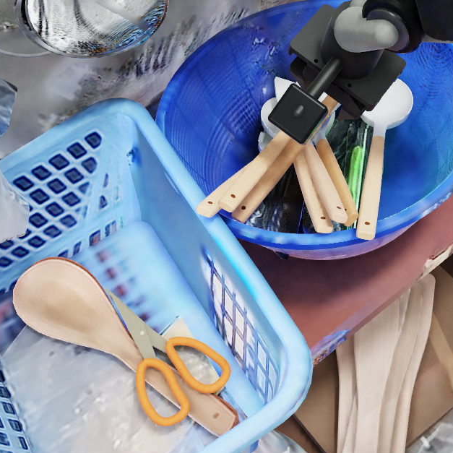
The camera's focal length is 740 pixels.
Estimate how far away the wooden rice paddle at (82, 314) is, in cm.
83.7
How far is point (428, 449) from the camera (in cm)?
113.0
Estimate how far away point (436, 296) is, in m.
1.241
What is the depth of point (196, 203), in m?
0.702
